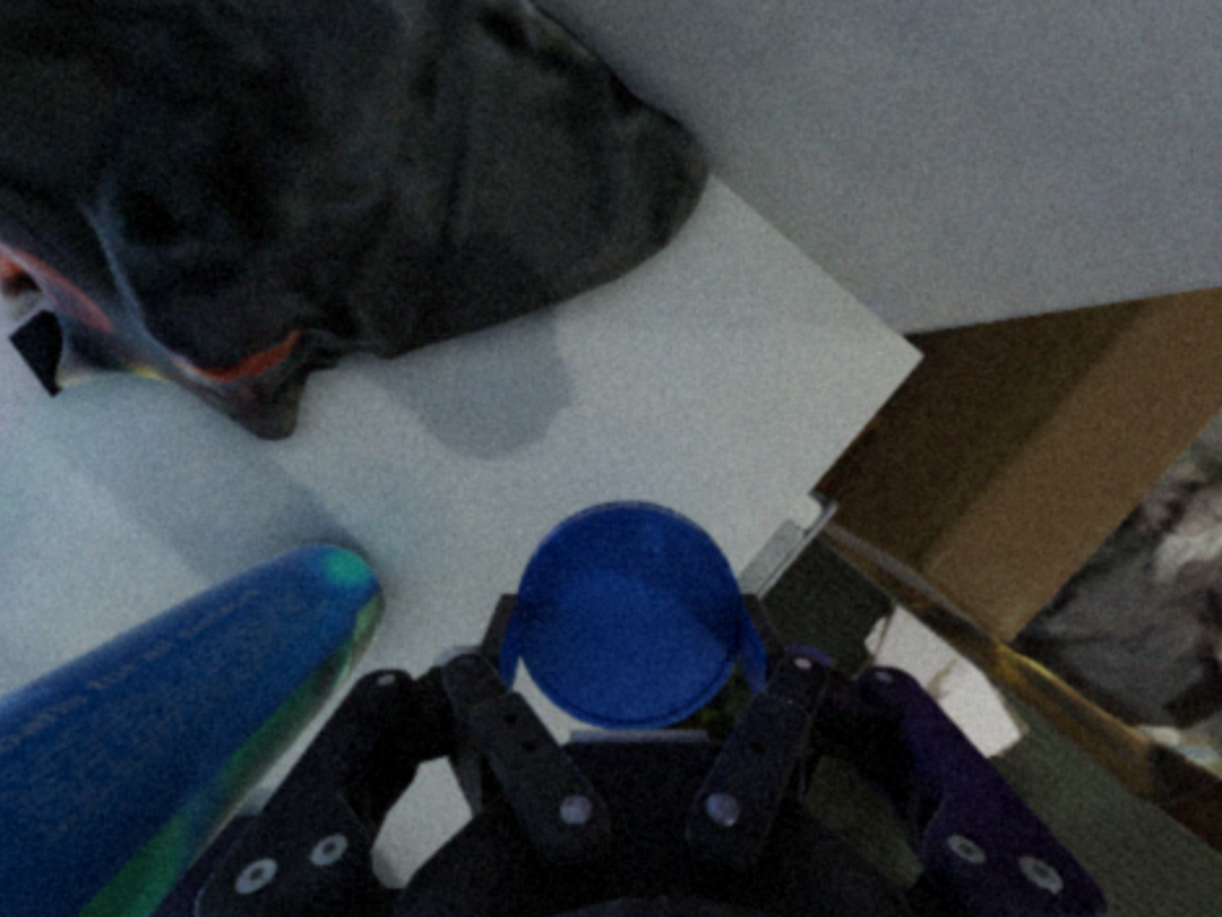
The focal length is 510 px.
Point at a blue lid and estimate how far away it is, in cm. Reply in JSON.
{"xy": [597, 629], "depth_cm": 17.4}
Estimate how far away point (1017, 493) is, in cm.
37.7
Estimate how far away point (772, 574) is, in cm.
46.3
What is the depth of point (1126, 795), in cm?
115.6
